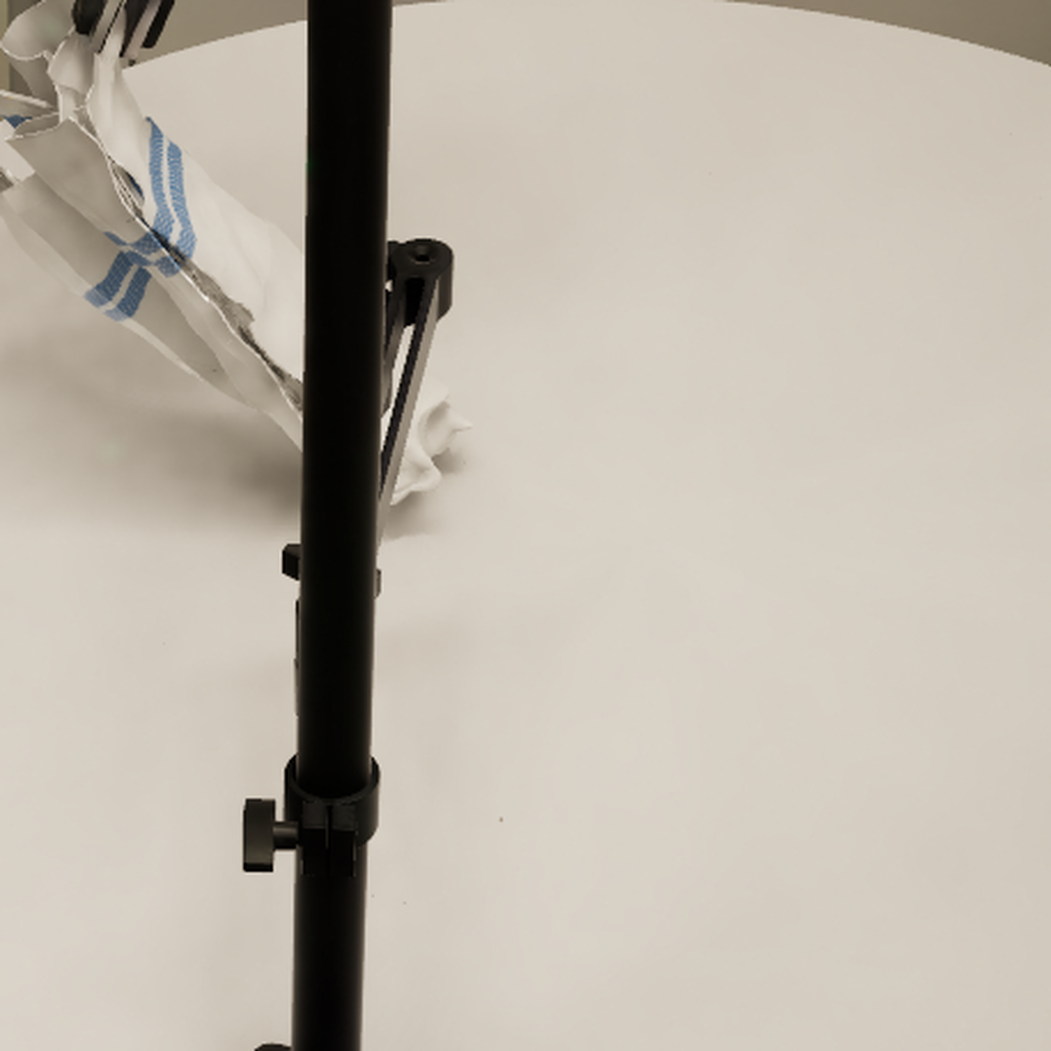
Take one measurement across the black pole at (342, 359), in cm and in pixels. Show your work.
Actual size ≈ 2.7 cm
Edge pixels: (303, 359), (383, 360)
Size in the image = √((383 − 303)² + (360 − 359)²) = 80 px
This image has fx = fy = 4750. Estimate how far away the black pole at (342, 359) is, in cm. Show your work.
Distance = focal length × actual size / size in the image = 4750 × 2.7 / 80 = 160.3 cm
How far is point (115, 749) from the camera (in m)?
2.054
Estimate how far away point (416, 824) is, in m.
2.017
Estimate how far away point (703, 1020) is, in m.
1.927
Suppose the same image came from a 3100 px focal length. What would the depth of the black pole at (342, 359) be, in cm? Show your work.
Distance = focal length × actual size / size in the image = 3100 × 2.7 / 80 = 104.6 cm
